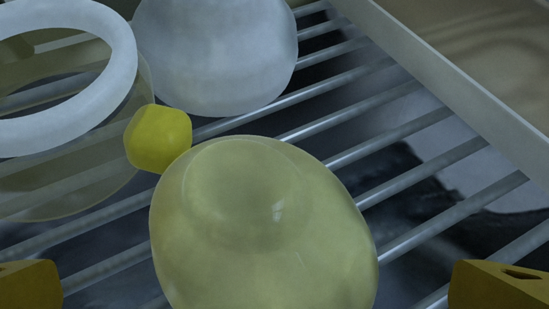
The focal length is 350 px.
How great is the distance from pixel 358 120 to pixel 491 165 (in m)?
0.090

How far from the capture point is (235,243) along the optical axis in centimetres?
7.2

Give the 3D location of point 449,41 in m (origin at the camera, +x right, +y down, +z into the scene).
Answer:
(0.083, -0.054, 0.166)

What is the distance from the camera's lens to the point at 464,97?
14.3cm

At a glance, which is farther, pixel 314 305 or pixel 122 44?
pixel 122 44

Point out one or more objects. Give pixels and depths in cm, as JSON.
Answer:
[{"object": "white-rimmed container", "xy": [58, 188], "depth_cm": 11.2}]

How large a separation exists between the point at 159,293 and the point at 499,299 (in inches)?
11.07

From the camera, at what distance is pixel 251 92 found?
14.2 cm

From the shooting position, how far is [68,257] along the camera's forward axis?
21.4 centimetres

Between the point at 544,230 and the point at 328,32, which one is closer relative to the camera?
the point at 544,230

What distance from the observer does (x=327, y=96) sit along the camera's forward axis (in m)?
0.218

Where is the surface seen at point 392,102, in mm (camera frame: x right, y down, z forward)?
(83, -36, 245)

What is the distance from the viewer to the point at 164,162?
0.122m

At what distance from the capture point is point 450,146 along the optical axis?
24.2 cm

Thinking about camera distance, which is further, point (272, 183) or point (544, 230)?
point (544, 230)

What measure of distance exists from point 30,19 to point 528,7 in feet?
0.767

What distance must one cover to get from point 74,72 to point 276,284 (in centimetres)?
16.1

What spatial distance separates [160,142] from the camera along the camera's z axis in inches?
4.66
